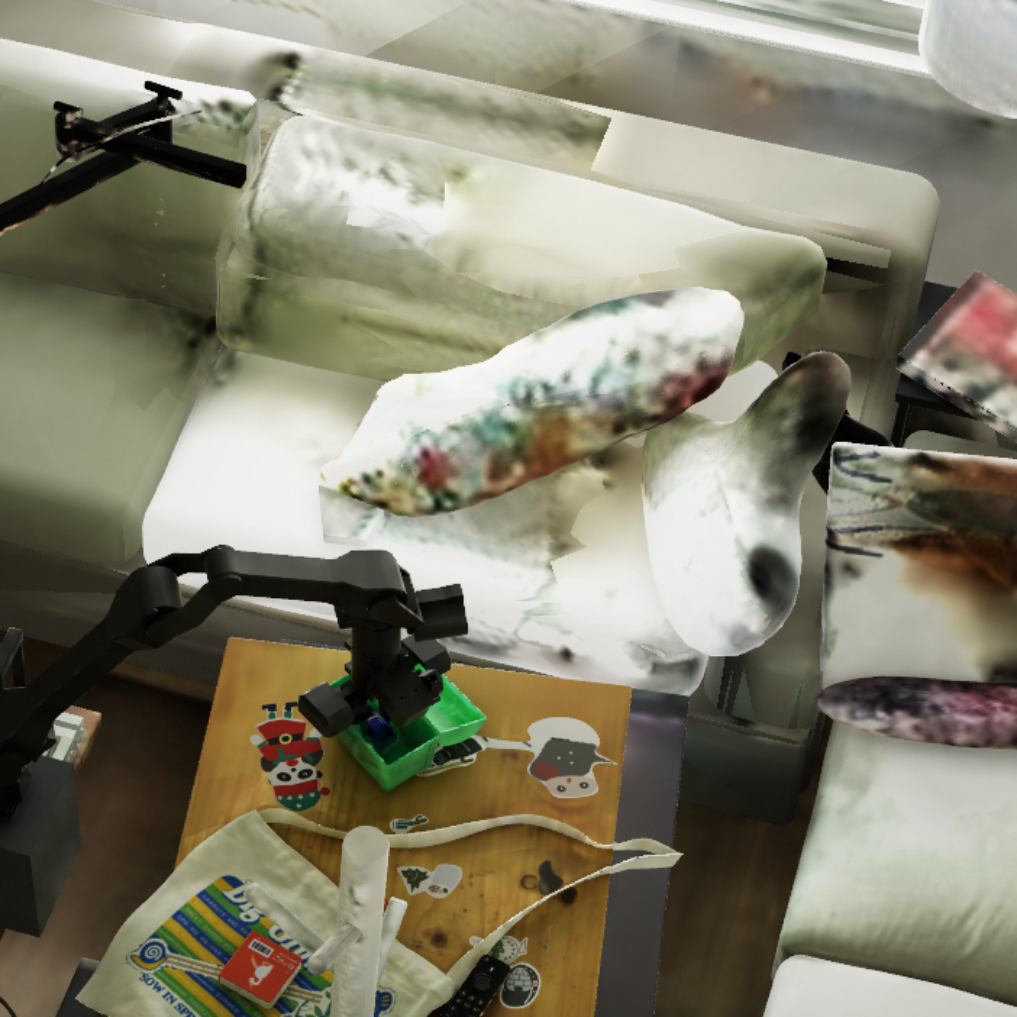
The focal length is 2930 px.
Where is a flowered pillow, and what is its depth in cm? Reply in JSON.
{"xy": [430, 419], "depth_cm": 439.5}
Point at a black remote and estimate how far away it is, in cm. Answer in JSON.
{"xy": [478, 988], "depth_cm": 326.7}
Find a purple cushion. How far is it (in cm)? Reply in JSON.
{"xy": [1001, 706], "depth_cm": 416.5}
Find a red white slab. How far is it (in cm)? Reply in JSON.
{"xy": [1013, 383], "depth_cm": 441.2}
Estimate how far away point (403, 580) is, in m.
3.340
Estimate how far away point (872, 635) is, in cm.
418.5
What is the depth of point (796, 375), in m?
4.192
